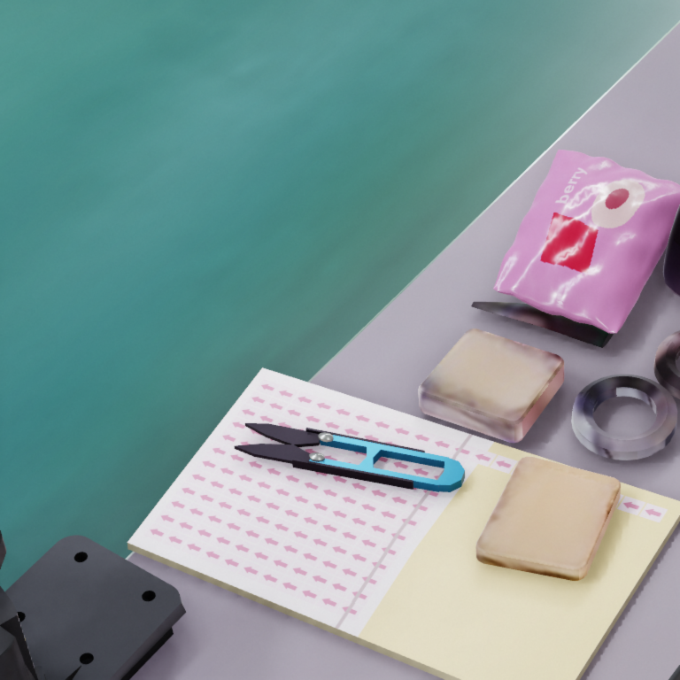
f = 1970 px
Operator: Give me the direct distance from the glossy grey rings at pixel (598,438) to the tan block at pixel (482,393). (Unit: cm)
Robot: About 5.9 cm apart.
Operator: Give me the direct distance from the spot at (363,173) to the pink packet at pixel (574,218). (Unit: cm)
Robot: About 16.9 cm apart.
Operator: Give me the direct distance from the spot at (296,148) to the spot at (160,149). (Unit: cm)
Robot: About 8.0 cm apart.
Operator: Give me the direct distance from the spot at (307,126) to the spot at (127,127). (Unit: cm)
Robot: About 10.8 cm apart.
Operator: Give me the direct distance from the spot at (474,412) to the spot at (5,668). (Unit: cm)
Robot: About 26.3 cm apart.
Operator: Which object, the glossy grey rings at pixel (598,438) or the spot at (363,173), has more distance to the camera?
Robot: It's the spot at (363,173).
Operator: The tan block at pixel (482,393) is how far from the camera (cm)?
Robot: Roughly 92.3 cm from the viewpoint.
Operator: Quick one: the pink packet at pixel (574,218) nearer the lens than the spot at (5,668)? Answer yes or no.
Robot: no
